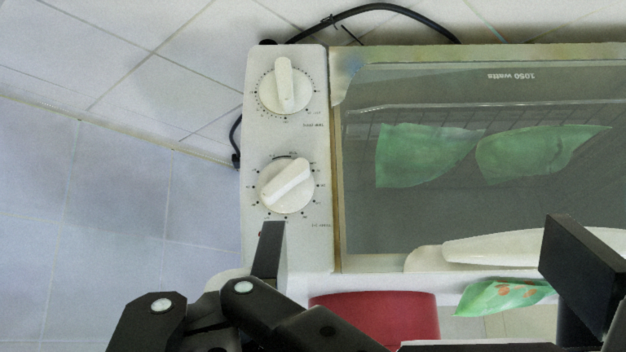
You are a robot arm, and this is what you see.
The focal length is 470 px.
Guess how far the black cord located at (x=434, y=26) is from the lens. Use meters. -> 0.377 meters
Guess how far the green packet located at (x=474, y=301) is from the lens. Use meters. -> 0.343 meters
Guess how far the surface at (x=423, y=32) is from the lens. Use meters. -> 0.392 meters
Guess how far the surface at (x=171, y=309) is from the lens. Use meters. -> 0.104 meters
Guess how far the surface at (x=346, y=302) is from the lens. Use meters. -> 0.382 meters
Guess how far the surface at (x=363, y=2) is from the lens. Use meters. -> 0.358 meters
